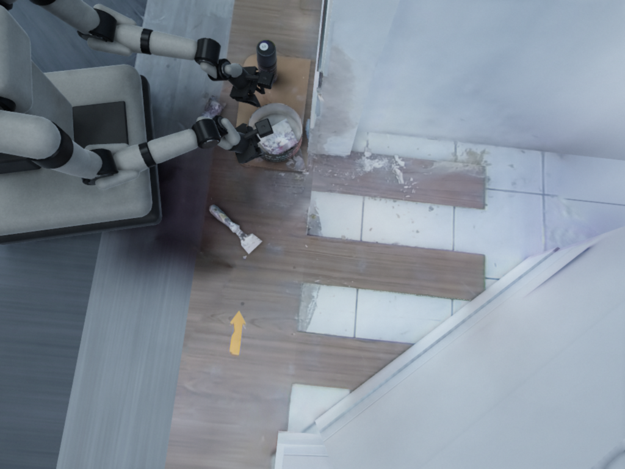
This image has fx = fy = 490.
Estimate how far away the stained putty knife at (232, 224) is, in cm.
156.6
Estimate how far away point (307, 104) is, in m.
1.665
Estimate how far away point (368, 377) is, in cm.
148.2
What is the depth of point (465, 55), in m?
1.190
